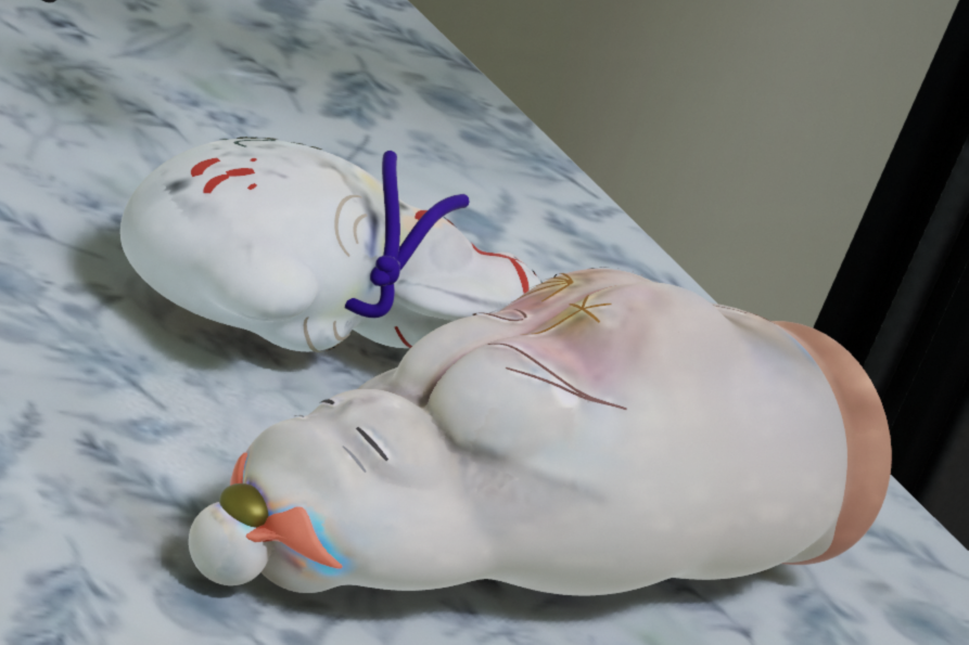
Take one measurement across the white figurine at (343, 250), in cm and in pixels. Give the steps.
True span ~ 13.2 cm
Opposite edges: (120, 226), (533, 271)
Span in the image = sqrt((533 - 120)**2 + (271 - 226)**2) = 415 px
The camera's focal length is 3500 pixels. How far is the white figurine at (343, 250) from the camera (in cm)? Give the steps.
Depth = focal length * true span / span in the image = 3500 * 13.2 / 415 = 111.3 cm
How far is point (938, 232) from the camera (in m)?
1.539
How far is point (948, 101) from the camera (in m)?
1.543
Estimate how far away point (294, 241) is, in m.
1.062
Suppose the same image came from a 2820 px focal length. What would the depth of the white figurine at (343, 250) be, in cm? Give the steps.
Depth = focal length * true span / span in the image = 2820 * 13.2 / 415 = 89.7 cm
